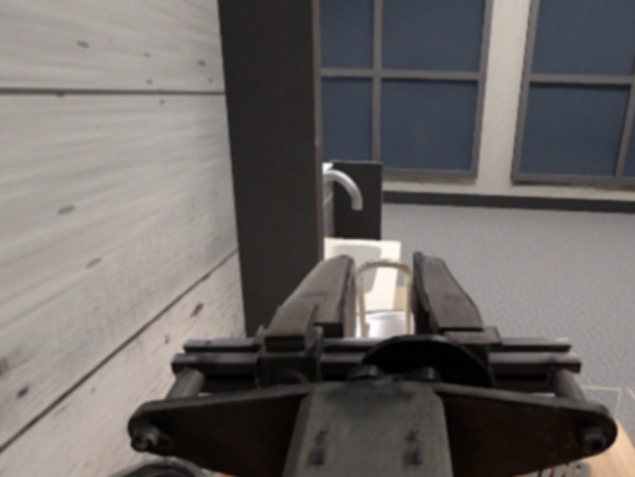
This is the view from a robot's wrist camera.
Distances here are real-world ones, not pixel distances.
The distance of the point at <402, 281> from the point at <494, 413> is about 1.95 m.
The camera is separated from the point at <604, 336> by 1.45 m.
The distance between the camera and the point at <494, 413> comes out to 0.08 m.
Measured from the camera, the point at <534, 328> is 1.54 m away.
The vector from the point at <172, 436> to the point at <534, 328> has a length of 1.69 m.
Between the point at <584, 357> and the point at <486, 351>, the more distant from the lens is the point at <584, 357>.
